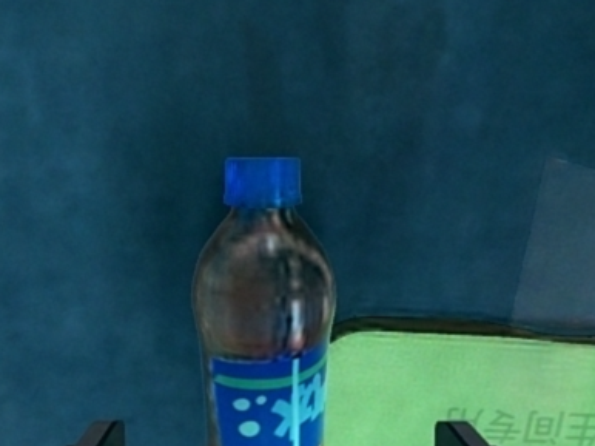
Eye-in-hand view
depth of the cola bottle at (x=267, y=341)
Measure in mm. Leave out the unit.

97

Judge whether the surface at (x=235, y=42) lies more than 200 mm away from the camera. Yes or no?

No.

What is the direct line distance between the cola bottle at (x=267, y=341) and the surface at (x=235, y=42), in mm? Leave out the unit.

127

Identify whichever of the surface at (x=484, y=270) and the surface at (x=116, y=260) lies farther from the camera.

surface at (x=484, y=270)

Order the surface at (x=591, y=388) and the surface at (x=302, y=133) by distance to the camera: which is closest?

surface at (x=302, y=133)

Let me know the depth of the surface at (x=372, y=84). Measure in mm. Leave out the unit.

139

Say the depth of the surface at (x=358, y=93). Measure in mm. Leave out the unit.

139

What's the distance between the surface at (x=358, y=93) and the surface at (x=484, y=270), in mm? Leave out the unit.

114

